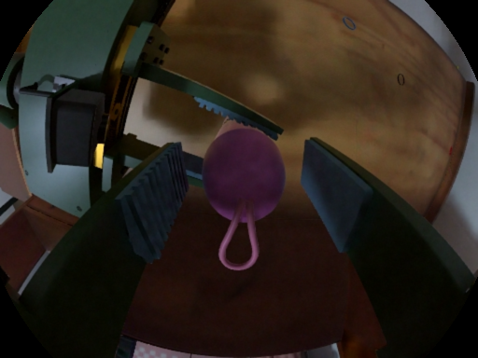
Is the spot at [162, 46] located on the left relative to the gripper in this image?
Yes.
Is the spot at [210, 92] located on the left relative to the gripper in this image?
Yes.
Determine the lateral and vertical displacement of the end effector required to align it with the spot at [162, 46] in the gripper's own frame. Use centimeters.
Go 4.2 cm to the left and 6.1 cm up.
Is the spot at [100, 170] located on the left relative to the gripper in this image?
Yes.
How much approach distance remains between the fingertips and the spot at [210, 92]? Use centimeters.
1.0 cm.
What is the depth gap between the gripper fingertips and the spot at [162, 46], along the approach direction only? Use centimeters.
1.9 cm more.
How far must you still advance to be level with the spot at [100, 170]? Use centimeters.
Approximately 0.7 cm.
